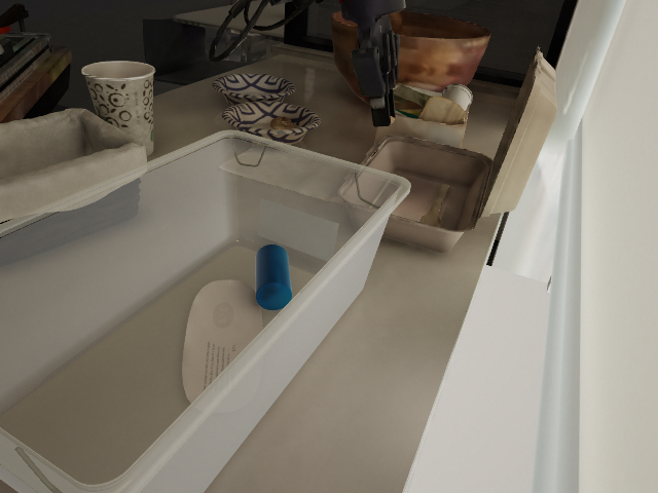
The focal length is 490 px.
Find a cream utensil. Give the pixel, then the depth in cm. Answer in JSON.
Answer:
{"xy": [425, 219], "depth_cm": 59.0}

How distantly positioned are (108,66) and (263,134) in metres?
0.22

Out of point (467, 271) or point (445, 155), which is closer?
point (467, 271)

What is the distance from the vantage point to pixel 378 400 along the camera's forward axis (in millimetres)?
364

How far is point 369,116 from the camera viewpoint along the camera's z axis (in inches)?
35.80

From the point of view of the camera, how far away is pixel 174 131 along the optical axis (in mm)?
768

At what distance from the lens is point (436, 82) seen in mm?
863

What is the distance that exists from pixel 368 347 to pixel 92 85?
18.95 inches

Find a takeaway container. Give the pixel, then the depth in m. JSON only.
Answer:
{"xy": [424, 158], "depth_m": 0.701}

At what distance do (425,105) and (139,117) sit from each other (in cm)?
40.7

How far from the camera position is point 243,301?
1.433 ft

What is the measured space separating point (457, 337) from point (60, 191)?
385 millimetres

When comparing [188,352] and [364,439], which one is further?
[188,352]

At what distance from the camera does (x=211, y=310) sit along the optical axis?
423 mm

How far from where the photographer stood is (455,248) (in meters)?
0.55

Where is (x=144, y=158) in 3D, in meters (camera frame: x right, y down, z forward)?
(-0.192, -0.091, 0.508)

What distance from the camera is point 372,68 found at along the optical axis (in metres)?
0.54

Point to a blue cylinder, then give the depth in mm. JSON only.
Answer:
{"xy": [271, 286], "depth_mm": 417}

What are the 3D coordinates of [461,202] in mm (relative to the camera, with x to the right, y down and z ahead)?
(174, -58, 643)

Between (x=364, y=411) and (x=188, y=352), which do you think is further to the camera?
(x=188, y=352)
